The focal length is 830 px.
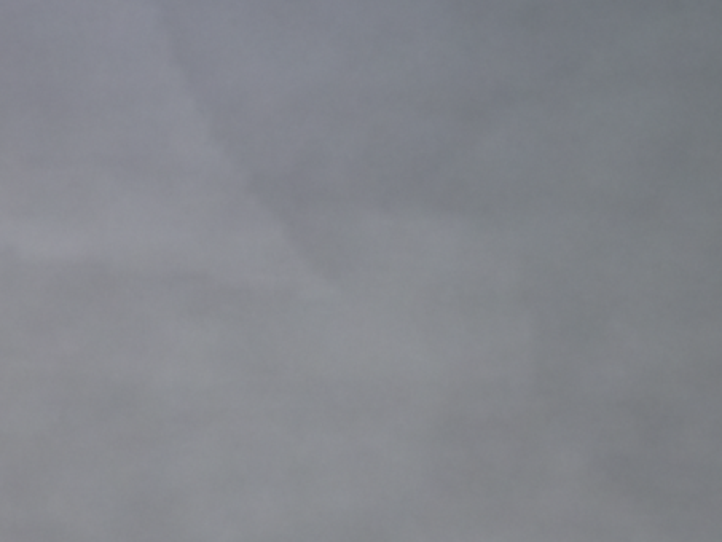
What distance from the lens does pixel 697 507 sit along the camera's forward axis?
3.4cm

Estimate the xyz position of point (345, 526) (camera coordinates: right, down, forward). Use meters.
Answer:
(-0.001, 0.011, 0.033)

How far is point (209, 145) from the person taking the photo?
0.027 m

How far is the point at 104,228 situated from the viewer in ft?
0.092

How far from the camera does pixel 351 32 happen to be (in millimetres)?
27

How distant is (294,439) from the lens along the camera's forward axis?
32 mm

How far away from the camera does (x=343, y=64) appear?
0.027 meters

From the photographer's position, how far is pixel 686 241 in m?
0.030

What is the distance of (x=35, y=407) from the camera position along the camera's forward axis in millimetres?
30

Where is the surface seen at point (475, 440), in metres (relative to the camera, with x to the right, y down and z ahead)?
(0.004, 0.007, 0.032)

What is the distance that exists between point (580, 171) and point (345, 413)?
0.037ft

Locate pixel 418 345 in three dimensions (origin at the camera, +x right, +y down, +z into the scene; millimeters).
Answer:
(2, 3, 30)

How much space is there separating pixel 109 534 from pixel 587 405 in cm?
2.0

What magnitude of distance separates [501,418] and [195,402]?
0.038ft

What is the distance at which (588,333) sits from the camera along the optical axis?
3.1 cm
